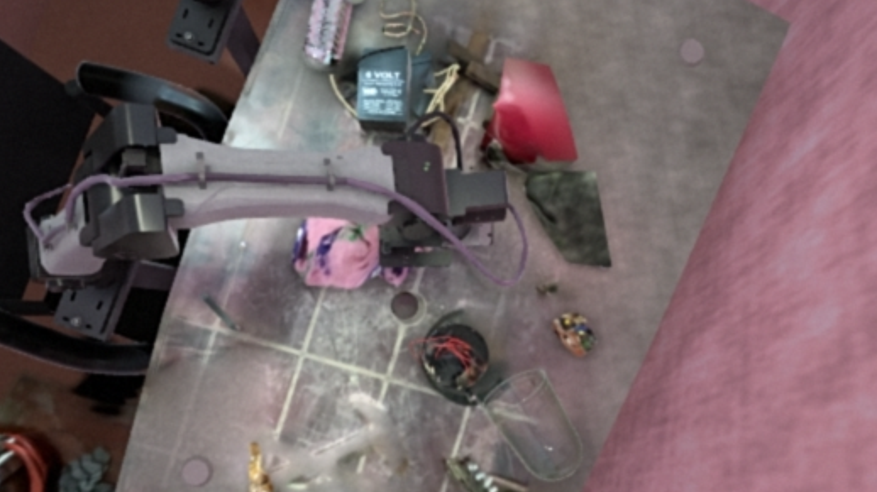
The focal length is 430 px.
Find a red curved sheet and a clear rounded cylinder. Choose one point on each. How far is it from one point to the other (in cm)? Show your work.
Red curved sheet: pixel (527, 147), depth ≈ 64.0 cm
Clear rounded cylinder: pixel (522, 420), depth ≈ 60.5 cm
Difference across the image ≈ 39.2 cm
Depth difference = 64.0 − 60.5 = 3.5 cm
Total distance = √(difference across the image² + depth difference²) = √(39.2² + 3.5²) = 39.4 cm
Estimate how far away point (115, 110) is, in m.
0.303
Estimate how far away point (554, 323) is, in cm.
70.5
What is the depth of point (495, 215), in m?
0.485
